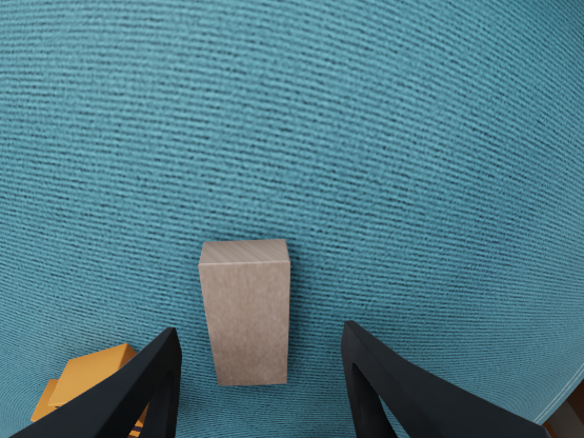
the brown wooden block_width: 0.027 meters
